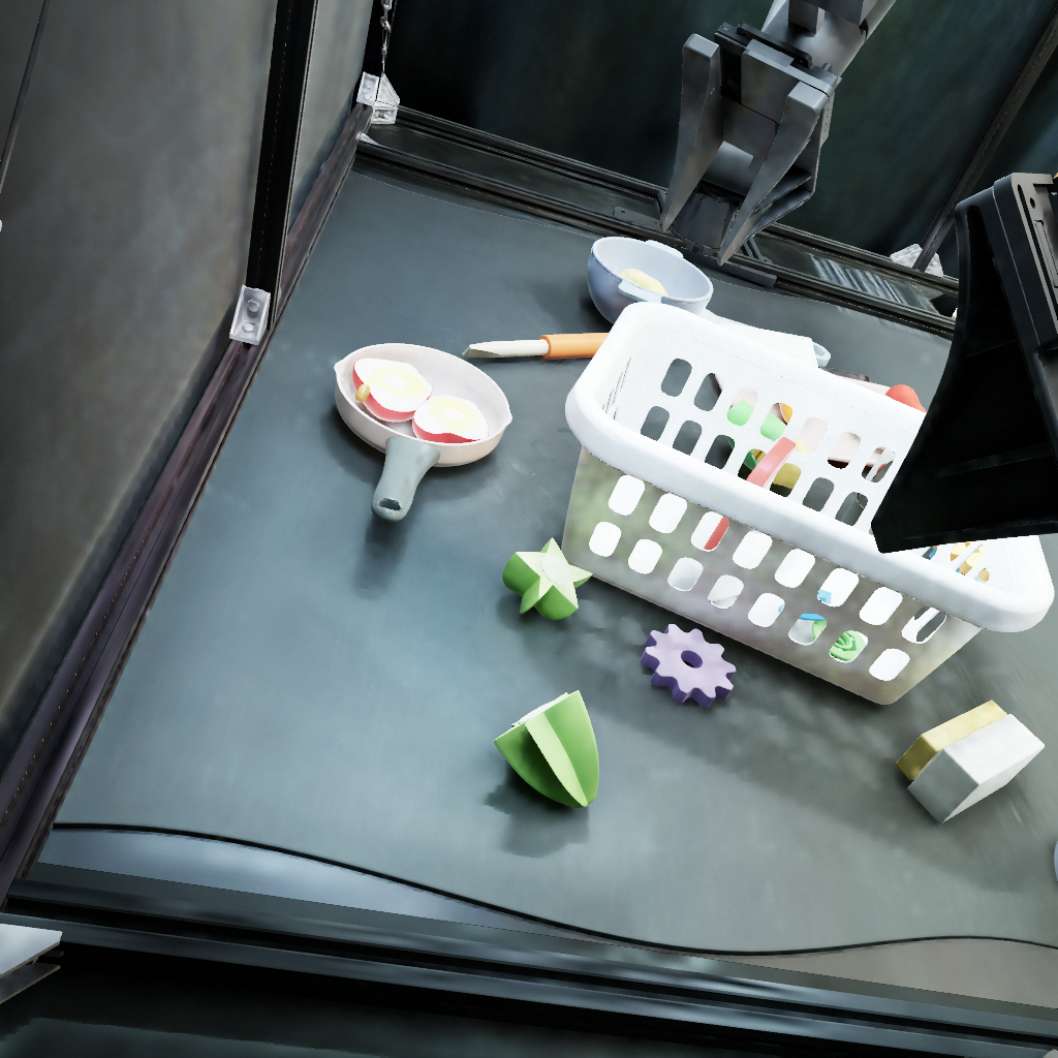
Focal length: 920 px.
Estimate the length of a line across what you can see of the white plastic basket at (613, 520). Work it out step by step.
Real size: about 26.2 cm
Edges: (565, 408), (1040, 620)
Size in the image = sqrt((1040 - 565)^2 + (620 - 408)^2) = 520 px
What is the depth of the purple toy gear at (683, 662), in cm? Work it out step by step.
Real size: about 5.4 cm
Edges: (647, 637), (728, 694)
Size in the image = sqrt((728 - 647)^2 + (694 - 637)^2) = 99 px
Depth = focal length * real size / size in the image = 920 * 5.4 / 99 = 50.2 cm
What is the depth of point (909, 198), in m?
1.226
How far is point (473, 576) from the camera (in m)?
0.531
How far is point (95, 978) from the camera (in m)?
0.317
